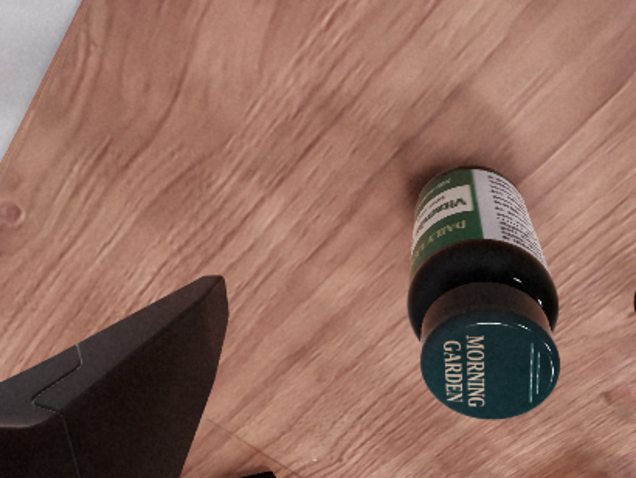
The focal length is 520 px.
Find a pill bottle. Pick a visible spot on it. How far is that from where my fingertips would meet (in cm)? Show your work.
Where the fingertips would meet: pixel (430, 294), depth ≈ 11.0 cm
Pill bottle: pixel (470, 332), depth ≈ 14.1 cm
Ahead = object depth - fingertip depth = 14.1 - 11.0 = 3.1 cm
Right of the fingertips ≈ 1.5 cm
Down from the fingertips ≈ 1.6 cm
Straight-line distance = sqrt(ahead^2 + right^2 + down^2) = sqrt(3.1^2 + 1.5^2 + 1.6^2) = 3.8 cm
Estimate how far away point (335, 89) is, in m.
0.23
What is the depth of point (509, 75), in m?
0.22
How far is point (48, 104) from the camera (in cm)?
25.1
